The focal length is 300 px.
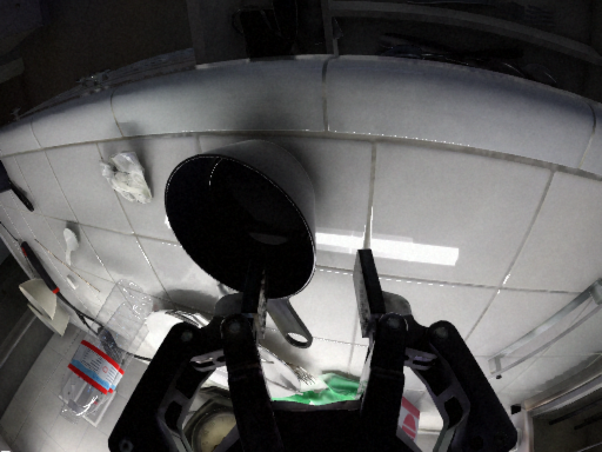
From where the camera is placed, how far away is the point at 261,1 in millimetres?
261

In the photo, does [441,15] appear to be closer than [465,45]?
Yes

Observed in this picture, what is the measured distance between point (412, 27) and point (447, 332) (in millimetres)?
283

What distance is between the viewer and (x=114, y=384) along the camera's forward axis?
31.1 cm

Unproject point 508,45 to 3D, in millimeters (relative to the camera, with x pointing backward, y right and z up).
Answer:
(-211, 213, 185)

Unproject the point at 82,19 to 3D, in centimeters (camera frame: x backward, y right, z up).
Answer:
(-96.3, -112.0, 106.0)

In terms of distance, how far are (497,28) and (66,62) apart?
1.960 metres

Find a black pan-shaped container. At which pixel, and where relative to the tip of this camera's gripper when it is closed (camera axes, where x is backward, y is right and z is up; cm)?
[225,192], offset (-3.5, -5.3, 3.8)

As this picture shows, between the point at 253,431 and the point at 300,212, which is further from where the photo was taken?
the point at 300,212

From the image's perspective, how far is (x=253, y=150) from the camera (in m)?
0.140

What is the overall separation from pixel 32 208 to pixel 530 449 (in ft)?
2.568

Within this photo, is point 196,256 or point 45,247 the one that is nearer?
point 196,256

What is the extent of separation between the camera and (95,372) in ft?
0.808

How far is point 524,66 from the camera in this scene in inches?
8.56

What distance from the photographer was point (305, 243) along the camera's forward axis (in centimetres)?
18.6

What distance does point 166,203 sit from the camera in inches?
5.99

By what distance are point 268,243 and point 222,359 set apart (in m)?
0.102

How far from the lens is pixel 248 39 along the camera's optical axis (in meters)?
0.272
